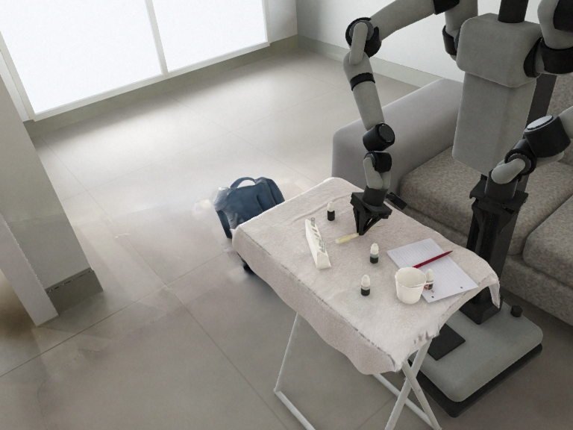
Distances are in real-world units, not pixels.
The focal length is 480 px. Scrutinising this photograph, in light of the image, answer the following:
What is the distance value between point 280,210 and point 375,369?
21.94 inches

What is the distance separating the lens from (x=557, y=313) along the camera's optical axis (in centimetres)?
184.0

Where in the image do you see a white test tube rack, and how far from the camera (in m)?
(318, 254), 1.184 m

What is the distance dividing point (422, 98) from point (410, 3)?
1.298 metres

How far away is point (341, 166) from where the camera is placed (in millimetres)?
2301

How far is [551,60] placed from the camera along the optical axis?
3.479 feet

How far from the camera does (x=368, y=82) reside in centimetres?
122.0

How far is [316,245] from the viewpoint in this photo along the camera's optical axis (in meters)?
1.199

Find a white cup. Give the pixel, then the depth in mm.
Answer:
[418, 275], 1111 mm

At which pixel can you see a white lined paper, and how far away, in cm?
[443, 269], 117.8 cm

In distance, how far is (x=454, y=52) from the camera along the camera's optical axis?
1.310 metres

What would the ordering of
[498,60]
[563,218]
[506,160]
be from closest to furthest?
[506,160], [498,60], [563,218]

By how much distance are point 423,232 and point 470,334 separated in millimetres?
689

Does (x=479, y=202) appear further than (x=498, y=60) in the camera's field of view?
No

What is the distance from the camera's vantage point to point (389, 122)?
7.436ft

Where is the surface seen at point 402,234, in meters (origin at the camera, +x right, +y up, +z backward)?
(0.317, -0.052, -1.302)

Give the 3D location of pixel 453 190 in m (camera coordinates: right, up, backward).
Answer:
(0.722, 0.105, -2.057)

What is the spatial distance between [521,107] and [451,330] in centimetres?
90.9

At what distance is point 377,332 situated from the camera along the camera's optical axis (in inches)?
41.11

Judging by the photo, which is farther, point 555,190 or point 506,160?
point 555,190
